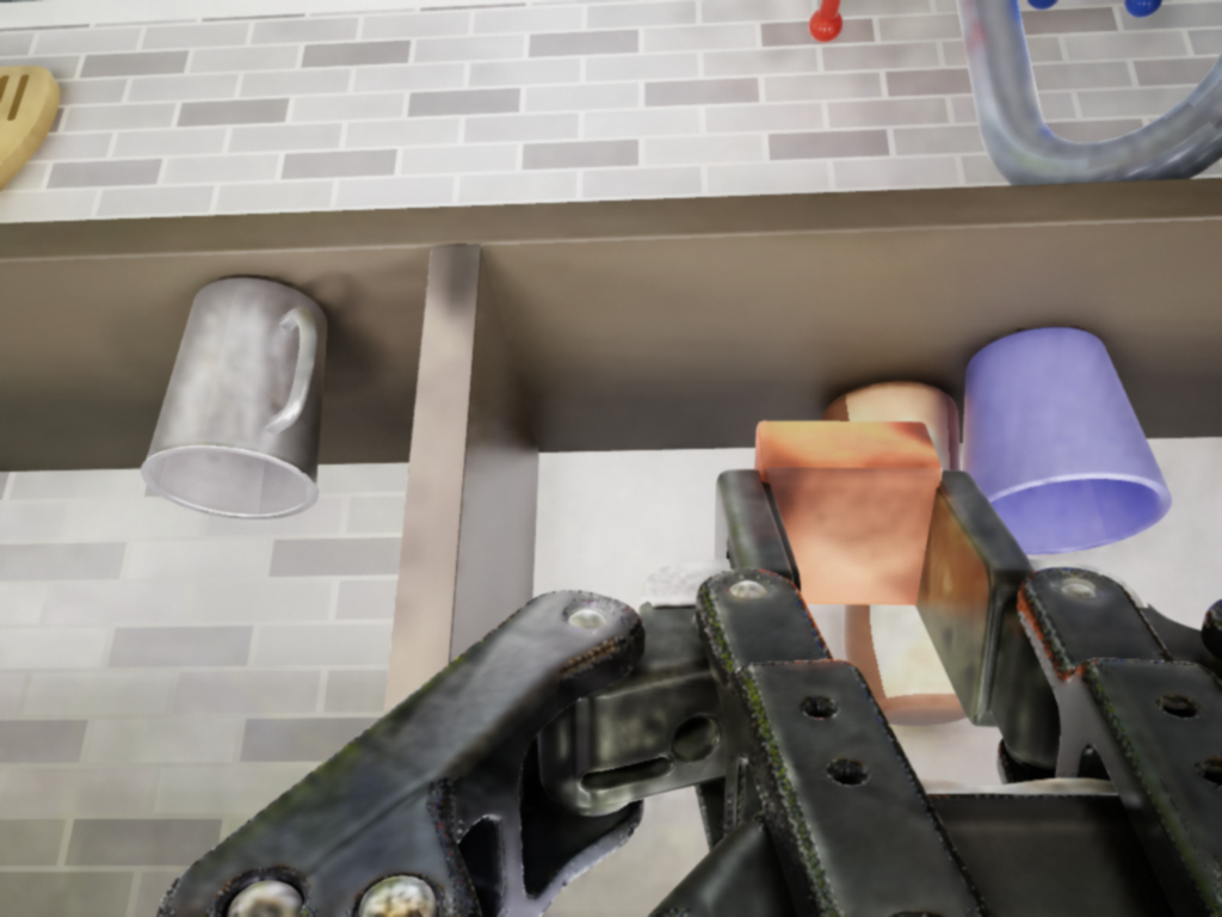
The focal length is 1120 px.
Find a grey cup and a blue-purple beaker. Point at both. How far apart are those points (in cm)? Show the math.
Grey cup: pixel (226, 406), depth ≈ 24.9 cm
Blue-purple beaker: pixel (1068, 411), depth ≈ 26.8 cm
Gap across the image ≈ 19.5 cm
Depth gap = 26.8 - 24.9 = 1.9 cm
Straight-line distance = √(gap across the image² + depth gap²) = √(19.5² + 1.9²) = 19.6 cm
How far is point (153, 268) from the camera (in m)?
0.267
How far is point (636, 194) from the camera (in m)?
0.402
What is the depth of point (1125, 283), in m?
0.269
